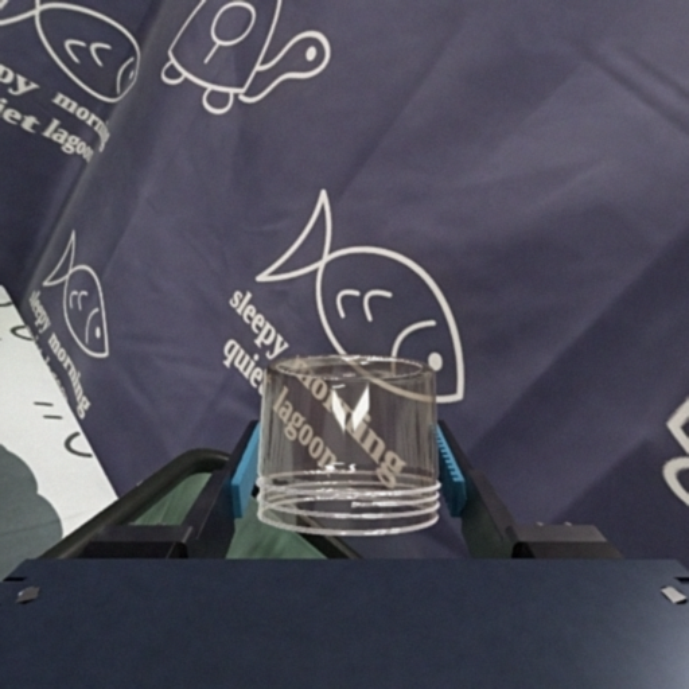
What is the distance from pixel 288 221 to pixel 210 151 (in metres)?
0.152

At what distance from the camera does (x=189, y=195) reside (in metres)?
0.486

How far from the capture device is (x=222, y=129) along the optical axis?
465mm

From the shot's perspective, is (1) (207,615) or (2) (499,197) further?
(2) (499,197)

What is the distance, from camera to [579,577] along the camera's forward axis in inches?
3.63

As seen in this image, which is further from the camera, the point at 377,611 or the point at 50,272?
the point at 50,272

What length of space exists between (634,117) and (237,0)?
1.454 feet

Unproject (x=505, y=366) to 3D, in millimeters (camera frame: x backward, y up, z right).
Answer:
(-308, -17, 122)

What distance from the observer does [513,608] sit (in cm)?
8.5

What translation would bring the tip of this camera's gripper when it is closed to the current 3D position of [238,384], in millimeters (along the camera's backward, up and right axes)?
(-254, 1, -119)

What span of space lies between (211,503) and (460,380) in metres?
0.243

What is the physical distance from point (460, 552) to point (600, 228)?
260 mm

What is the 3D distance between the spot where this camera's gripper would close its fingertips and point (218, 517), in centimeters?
7.8

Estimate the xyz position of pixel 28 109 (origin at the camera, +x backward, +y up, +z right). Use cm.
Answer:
(-61.3, 35.5, -47.7)

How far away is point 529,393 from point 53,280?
0.718m

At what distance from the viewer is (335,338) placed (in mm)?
387

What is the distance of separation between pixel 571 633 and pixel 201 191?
0.511 meters

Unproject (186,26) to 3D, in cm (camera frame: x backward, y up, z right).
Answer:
(-50.2, 39.4, -19.6)

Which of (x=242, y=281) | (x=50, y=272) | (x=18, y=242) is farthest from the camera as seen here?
(x=18, y=242)

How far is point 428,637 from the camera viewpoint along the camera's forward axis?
0.259 ft

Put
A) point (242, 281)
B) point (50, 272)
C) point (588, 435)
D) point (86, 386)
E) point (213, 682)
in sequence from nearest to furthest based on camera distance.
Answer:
1. point (213, 682)
2. point (588, 435)
3. point (242, 281)
4. point (86, 386)
5. point (50, 272)

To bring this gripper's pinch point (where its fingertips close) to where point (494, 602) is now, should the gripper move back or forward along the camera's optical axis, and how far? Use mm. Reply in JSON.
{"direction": "back", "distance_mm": 111}

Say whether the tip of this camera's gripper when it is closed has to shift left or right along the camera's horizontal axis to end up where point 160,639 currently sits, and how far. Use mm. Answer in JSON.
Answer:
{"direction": "left", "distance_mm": 37}

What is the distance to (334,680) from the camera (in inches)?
2.81

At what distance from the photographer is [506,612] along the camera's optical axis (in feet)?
0.275

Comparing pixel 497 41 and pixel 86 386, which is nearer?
pixel 497 41

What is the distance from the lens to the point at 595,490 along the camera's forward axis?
0.902ft
